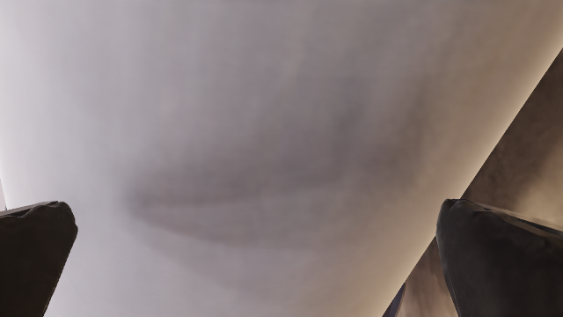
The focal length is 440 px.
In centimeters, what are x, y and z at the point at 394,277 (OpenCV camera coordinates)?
(4.4, 4.7, 17.2)

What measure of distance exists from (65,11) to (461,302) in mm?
101

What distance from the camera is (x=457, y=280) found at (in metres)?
0.096

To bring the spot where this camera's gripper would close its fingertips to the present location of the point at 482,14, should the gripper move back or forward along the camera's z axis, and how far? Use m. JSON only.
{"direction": "back", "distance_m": 0.020}

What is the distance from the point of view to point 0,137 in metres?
0.139

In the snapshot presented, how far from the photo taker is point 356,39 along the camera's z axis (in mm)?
81

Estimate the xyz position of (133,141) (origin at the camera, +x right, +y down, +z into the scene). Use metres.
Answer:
(-0.034, -0.004, 0.102)

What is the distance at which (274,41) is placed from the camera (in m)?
0.080

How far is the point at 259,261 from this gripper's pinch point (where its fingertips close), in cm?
3.3

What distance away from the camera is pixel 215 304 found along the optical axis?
5.63 inches

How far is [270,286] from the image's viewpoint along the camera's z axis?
0.451 ft

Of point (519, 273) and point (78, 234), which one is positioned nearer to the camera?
point (519, 273)

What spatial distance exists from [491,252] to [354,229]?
0.047m

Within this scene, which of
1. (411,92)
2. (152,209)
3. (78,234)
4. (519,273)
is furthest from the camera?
(78,234)

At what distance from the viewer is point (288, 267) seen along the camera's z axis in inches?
5.16

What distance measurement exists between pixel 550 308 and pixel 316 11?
0.059 meters

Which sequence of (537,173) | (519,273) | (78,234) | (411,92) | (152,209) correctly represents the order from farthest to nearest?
(537,173)
(78,234)
(152,209)
(411,92)
(519,273)

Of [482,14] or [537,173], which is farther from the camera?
[537,173]

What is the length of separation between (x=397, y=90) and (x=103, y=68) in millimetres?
61

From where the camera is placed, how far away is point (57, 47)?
9.4 centimetres

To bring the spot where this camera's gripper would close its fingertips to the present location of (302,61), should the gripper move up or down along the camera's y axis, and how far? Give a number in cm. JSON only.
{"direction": "up", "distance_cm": 2.6}

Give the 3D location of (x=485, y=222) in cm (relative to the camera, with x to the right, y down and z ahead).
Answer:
(3.9, 1.2, 8.3)

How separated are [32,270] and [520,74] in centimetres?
12.0

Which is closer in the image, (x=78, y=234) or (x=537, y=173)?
(x=78, y=234)

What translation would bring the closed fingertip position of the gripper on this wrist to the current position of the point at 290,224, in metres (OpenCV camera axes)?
(0.010, 0.011, 0.014)

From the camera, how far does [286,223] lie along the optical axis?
0.381 feet

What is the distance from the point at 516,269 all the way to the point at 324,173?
0.046m
